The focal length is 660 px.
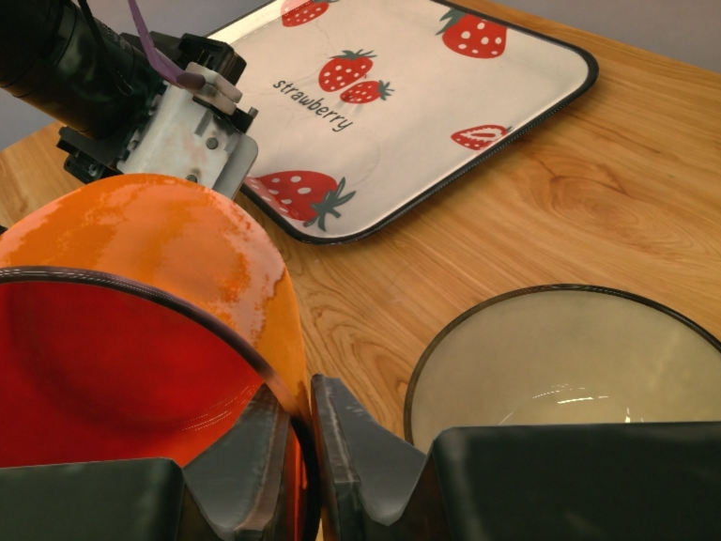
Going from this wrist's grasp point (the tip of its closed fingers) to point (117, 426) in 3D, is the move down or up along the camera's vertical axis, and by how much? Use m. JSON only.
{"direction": "down", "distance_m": 0.026}

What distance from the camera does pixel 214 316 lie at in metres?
0.108

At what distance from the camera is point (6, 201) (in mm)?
554

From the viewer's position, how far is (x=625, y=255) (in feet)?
1.276

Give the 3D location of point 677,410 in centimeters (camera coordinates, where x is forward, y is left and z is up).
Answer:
(28.7, -13.2, -5.9)

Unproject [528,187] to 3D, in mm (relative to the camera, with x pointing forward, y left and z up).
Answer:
(443, -109, 54)

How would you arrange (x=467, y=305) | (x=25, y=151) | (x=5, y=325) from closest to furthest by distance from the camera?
(x=5, y=325) < (x=467, y=305) < (x=25, y=151)

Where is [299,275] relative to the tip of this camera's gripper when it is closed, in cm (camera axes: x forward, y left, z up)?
(28.7, 2.6, 1.8)

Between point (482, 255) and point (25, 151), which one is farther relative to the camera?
point (25, 151)

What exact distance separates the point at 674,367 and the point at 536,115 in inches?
9.18

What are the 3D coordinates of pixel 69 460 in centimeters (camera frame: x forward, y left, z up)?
(17.9, 8.1, -5.3)

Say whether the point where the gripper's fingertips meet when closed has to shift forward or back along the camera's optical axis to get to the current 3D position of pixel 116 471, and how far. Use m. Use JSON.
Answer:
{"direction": "back", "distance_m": 0.109}

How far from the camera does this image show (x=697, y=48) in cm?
49.3

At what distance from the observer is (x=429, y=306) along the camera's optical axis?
39.0 cm

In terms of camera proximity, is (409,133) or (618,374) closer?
(618,374)

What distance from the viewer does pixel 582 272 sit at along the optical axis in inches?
15.21

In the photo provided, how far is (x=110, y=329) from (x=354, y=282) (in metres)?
0.235

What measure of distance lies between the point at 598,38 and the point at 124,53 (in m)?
0.381

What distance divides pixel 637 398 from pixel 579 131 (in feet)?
0.751

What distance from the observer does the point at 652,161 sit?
1.435ft

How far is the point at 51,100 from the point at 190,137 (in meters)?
0.084

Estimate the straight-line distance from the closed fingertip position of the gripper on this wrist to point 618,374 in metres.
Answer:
0.211

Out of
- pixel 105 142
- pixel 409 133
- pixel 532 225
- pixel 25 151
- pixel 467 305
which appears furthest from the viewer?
pixel 25 151

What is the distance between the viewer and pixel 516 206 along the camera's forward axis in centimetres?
43.3

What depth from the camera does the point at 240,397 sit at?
201 millimetres

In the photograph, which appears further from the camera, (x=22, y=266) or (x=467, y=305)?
(x=467, y=305)

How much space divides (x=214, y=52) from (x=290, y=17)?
34.5cm
